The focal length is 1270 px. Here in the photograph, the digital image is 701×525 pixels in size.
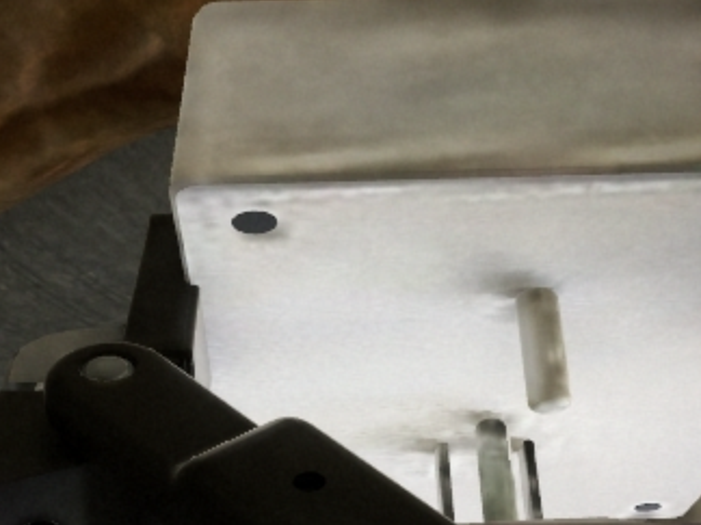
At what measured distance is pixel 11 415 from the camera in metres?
0.118

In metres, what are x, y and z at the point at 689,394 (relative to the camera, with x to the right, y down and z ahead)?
(0.045, 0.018, 0.174)

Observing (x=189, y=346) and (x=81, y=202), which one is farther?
(x=81, y=202)

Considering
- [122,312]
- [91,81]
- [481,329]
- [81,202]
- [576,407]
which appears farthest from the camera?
[122,312]

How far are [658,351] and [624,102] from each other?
0.150ft

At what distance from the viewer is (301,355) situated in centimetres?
15.6

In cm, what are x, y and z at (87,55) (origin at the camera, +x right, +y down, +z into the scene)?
(-6.5, -5.1, 30.7)

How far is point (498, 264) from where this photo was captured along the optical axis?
0.136m

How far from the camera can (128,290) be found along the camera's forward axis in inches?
17.18

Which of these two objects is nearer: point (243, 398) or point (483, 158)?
point (483, 158)

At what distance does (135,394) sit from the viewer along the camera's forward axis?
0.364 feet

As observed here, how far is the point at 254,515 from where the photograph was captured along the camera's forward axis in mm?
90

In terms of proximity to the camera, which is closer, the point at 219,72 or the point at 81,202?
the point at 219,72

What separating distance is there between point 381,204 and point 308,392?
0.050 meters

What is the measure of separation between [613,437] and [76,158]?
19.8cm

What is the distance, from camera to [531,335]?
0.456 ft

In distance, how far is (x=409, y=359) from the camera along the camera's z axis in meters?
0.159

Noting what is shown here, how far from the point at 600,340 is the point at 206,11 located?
0.063 meters

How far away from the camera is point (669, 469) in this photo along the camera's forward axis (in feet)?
0.668

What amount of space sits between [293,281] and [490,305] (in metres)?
0.024

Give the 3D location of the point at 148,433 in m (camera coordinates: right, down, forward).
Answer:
(-0.017, 0.014, 0.105)

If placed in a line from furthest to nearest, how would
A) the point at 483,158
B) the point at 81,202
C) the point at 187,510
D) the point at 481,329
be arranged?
the point at 81,202 > the point at 481,329 > the point at 483,158 > the point at 187,510
